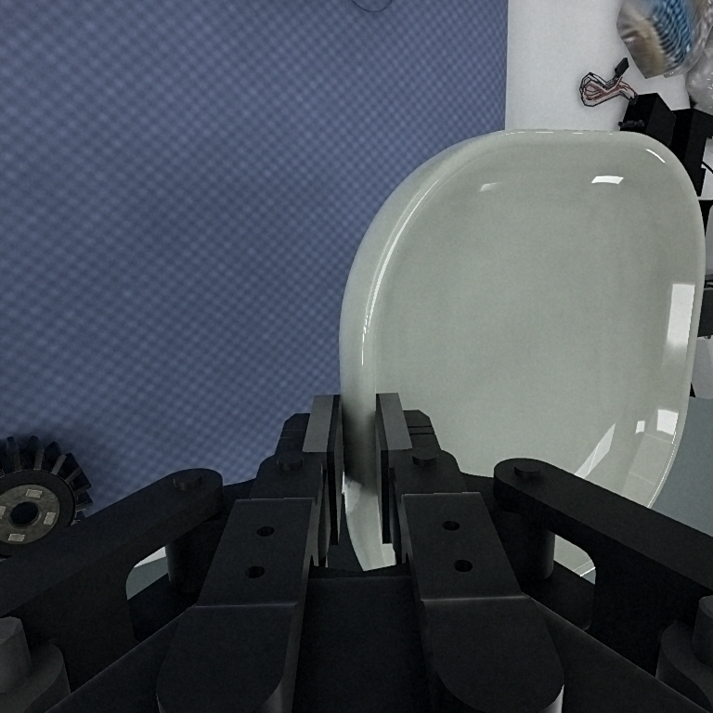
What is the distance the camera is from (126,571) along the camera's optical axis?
0.091 meters

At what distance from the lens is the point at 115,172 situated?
251 millimetres

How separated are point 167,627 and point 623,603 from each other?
0.065 meters

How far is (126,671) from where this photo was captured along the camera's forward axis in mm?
68

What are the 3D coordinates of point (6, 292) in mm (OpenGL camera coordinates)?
(-140, 25, -236)

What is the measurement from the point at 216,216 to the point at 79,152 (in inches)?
2.50

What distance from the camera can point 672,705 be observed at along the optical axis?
0.201 feet

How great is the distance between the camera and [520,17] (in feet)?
1.340

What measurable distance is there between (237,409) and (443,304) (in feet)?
0.542

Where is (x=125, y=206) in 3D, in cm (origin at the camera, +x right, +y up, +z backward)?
(-10.0, 6.5, -25.6)

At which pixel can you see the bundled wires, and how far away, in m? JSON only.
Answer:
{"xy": [606, 93], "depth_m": 0.473}

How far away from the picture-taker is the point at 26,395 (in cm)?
24.8

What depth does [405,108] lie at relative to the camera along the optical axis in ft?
1.087

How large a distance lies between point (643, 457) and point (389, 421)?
0.140 m

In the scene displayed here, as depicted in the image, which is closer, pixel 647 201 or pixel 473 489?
pixel 473 489

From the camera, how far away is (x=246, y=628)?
6.2 cm

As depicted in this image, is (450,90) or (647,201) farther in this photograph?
(450,90)

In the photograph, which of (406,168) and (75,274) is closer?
(75,274)
